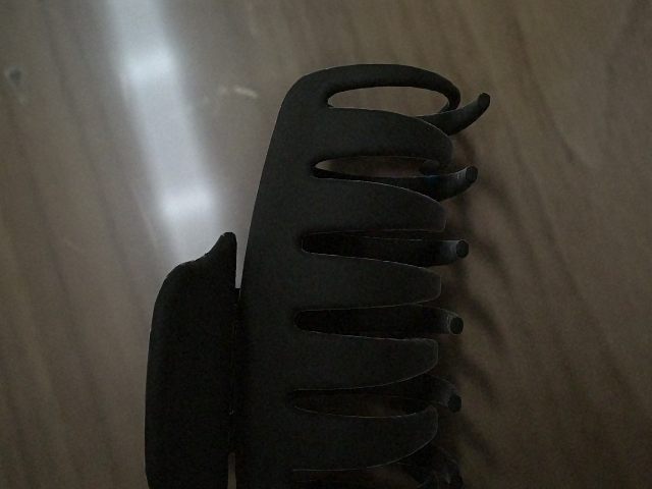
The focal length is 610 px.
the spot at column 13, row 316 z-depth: 12.8 centimeters
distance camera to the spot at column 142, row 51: 13.1 centimeters
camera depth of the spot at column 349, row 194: 9.5 centimeters
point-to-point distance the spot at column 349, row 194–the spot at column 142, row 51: 6.6 centimeters
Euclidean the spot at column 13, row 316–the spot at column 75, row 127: 4.2 centimeters
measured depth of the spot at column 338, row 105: 12.9 centimeters
